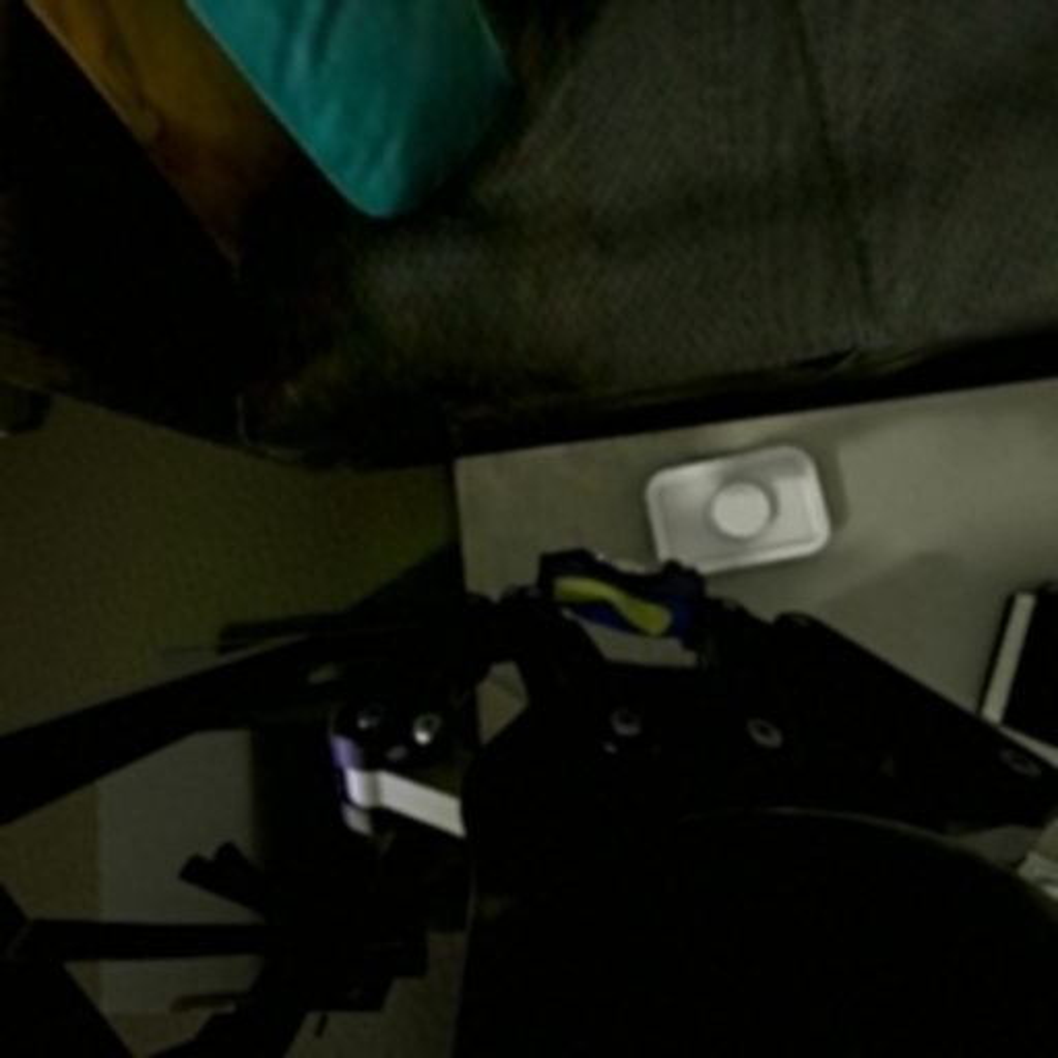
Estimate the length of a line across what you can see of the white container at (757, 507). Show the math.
Real size ≈ 16.0 cm
Edge pixels: (653, 529), (822, 494)
Size in pixels = √((822 − 653)² + (529 − 494)²) = 173 px
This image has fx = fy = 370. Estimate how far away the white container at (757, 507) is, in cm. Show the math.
Distance from the camera = focal length × real size / size in pixels = 370 × 16.0 / 173 = 34.2 cm
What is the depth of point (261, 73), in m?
0.312
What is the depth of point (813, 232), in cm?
47.2
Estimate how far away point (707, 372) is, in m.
0.468
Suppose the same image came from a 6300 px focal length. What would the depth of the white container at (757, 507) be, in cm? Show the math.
Distance from the camera = focal length × real size / size in pixels = 6300 × 16.0 / 173 = 582.7 cm
